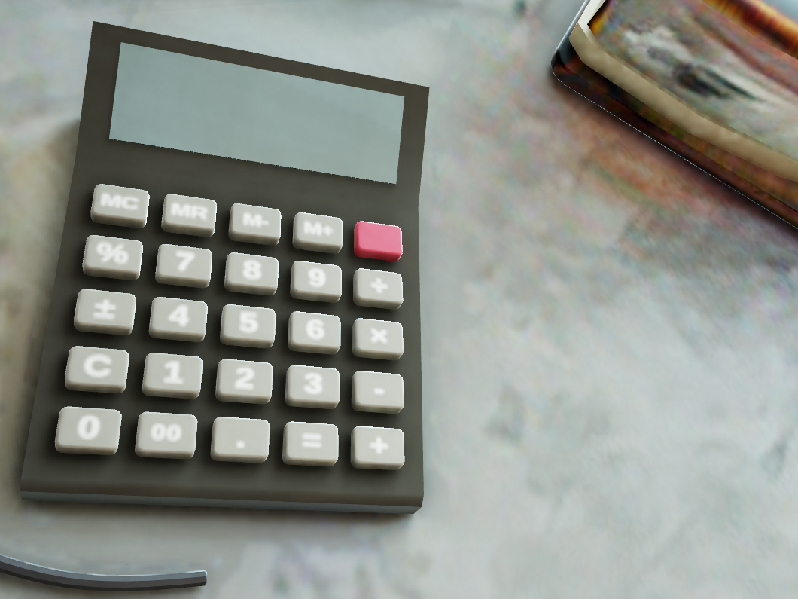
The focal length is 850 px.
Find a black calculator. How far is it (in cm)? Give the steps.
Location: (200, 300)
Endpoints: (219, 507), (289, 59)
Size in the image = √((289 - 219)² + (507 - 59)²) = 453 px
Real size ≈ 14.7 cm
Depth = focal length · real size / size in the image = 850 · 14.7 / 453 = 27.6 cm
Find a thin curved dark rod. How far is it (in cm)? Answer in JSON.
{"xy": [176, 581], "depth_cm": 23.1}
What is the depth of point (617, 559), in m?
0.28
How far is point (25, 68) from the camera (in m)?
0.30
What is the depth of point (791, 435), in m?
0.33
